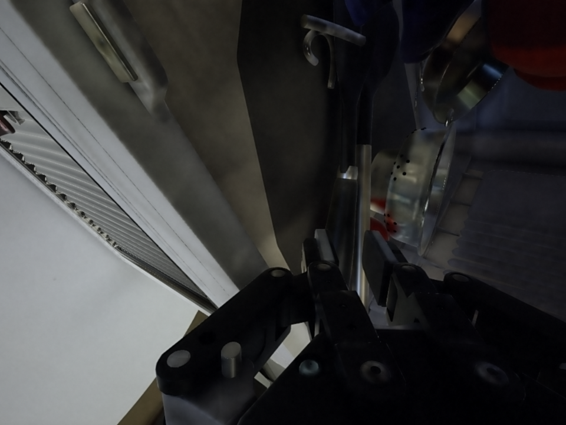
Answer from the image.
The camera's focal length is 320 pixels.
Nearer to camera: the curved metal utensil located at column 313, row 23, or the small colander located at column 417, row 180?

curved metal utensil

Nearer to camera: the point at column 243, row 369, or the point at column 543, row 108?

point at column 243, row 369

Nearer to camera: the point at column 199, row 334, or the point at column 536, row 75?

point at column 199, row 334

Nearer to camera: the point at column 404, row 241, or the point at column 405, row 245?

point at column 404, row 241

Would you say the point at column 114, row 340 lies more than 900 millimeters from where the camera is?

no

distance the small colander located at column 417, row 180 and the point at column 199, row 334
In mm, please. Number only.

172

